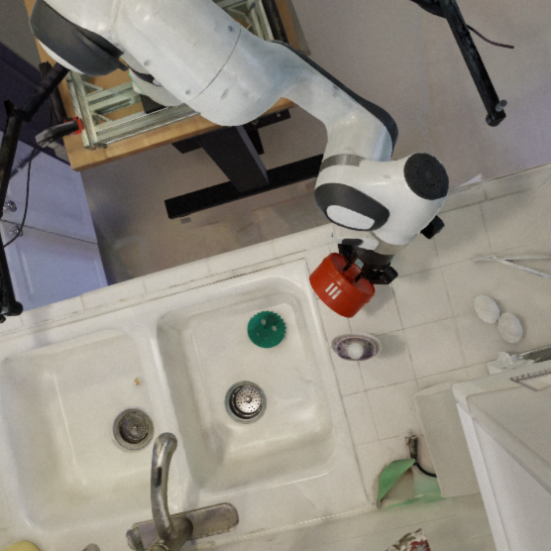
When you look at this picture and think about how far things are from the camera, which would you say is nearer, the spot at pixel (x=232, y=527) or the green round scrubber at (x=258, y=340)?
Answer:
spot at pixel (x=232, y=527)
quick q: the faucet at (x=197, y=524) under 70 centimeters from the cam? Yes or no?
Answer:
No.
How far does the camera sit from the spot at pixel (x=19, y=43)? Report lengths in cm. Roughly is fine. Just the number.
Answer:
198
Need depth of the spot at pixel (x=153, y=545) from the camera. Report lengths in cm. Roughly is fine. Just the number.
Answer:
107
Estimate the distance that separates the faucet at (x=197, y=524) and the green round scrubber at (x=258, y=340). Report lengths in cm. Roughly is fine. Just the number.
Answer:
45
How far into the scene is the spot at pixel (x=367, y=262), counting from the camera? Report lengths in cm. Roughly is fine. Just the number.
Answer:
92
Estimate depth: the green curved sheet at (x=400, y=469). Report lengths in cm. Roughly is fine. Just the number.
Answer:
113
So how far away from us is the white ovoid at (x=512, y=331) in this picture? Report lengths in cm. Roughly is fine. Just the number.
Answer:
110
